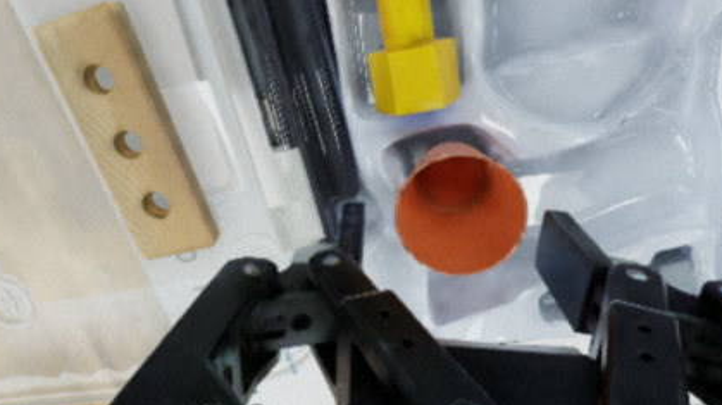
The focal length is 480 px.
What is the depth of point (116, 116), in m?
0.209
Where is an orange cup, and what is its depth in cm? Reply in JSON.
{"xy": [460, 186], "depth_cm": 20.1}
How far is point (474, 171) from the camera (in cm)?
19.8
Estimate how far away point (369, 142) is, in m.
0.174
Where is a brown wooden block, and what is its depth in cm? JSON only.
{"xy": [102, 128], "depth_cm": 21.2}
